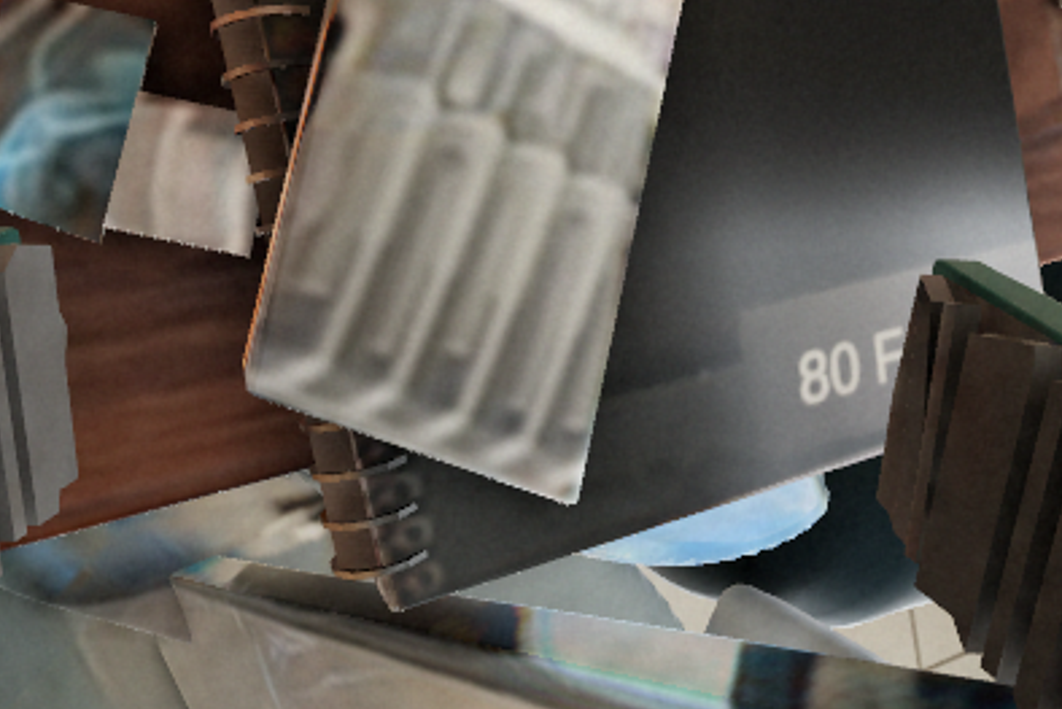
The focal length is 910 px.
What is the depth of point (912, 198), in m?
0.197
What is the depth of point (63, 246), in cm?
15.4
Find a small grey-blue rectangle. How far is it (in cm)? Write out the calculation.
Location: (87, 71)
Endpoints: (35, 220), (80, 5)
Apparent span = sqrt((80 - 35)^2 + (220 - 5)^2) = 220 px
Physical span: about 3.6 cm
Distance = focal length * physical span / apparent span = 910 * 3.6 / 220 = 14.9 cm
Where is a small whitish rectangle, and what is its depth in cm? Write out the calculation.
Location: (173, 160)
Endpoints: (176, 242), (204, 105)
Apparent span = sqrt((204 - 176)^2 + (242 - 105)^2) = 140 px
Physical span: about 2.4 cm
Distance = focal length * physical span / apparent span = 910 * 2.4 / 140 = 15.6 cm
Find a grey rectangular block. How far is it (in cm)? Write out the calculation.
Location: (502, 211)
Endpoints: (302, 114), (641, 193)
Apparent span = sqrt((641 - 302)^2 + (193 - 114)^2) = 348 px
Physical span: about 5.7 cm
Distance = focal length * physical span / apparent span = 910 * 5.7 / 348 = 14.9 cm
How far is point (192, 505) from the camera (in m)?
0.395
